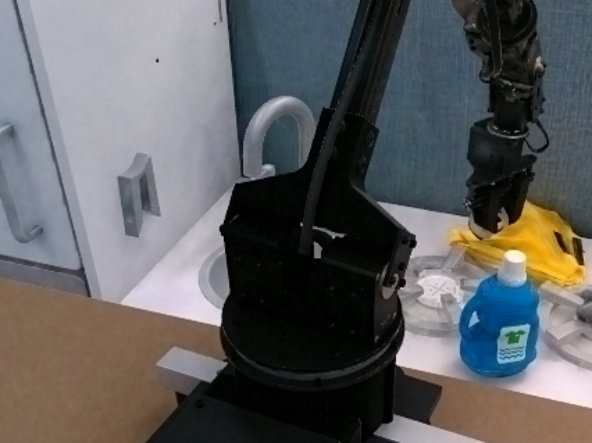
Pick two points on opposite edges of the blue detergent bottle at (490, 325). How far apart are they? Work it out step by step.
Physical size ≈ 7.1 cm
Endpoints: (458, 325), (538, 325)
Size in the image = 538 − 458 = 80 px
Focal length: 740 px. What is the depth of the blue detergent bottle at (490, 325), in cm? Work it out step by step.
Distance from the camera = focal length × physical size ÷ size in the image = 740 × 7.1 ÷ 80 = 65.7 cm
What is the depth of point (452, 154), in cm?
87.8
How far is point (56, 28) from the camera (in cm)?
58.5
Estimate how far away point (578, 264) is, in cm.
82.6
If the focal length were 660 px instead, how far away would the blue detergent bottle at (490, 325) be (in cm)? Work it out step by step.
Distance from the camera = focal length × physical size ÷ size in the image = 660 × 7.1 ÷ 80 = 58.6 cm
